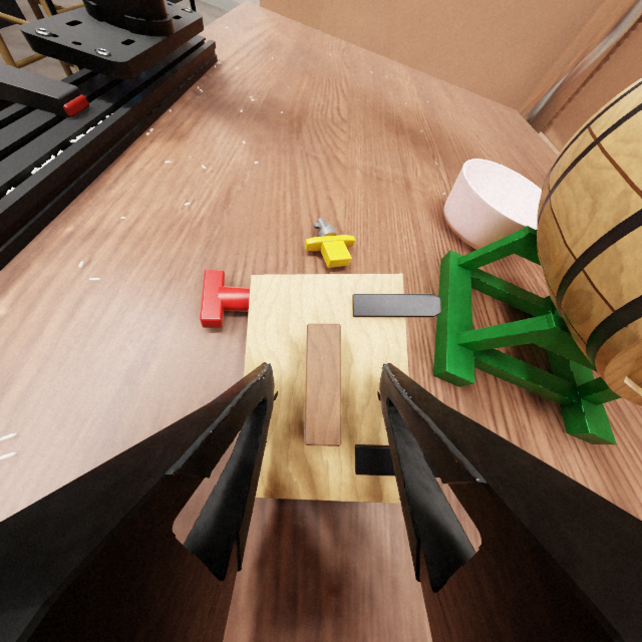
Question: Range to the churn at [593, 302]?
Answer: 98 mm

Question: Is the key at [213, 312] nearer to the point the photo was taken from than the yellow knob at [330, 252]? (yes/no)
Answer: Yes

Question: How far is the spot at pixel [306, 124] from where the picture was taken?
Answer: 300 mm

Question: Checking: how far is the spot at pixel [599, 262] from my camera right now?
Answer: 96 mm

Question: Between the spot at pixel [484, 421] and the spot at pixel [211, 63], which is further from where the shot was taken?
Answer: The spot at pixel [211, 63]

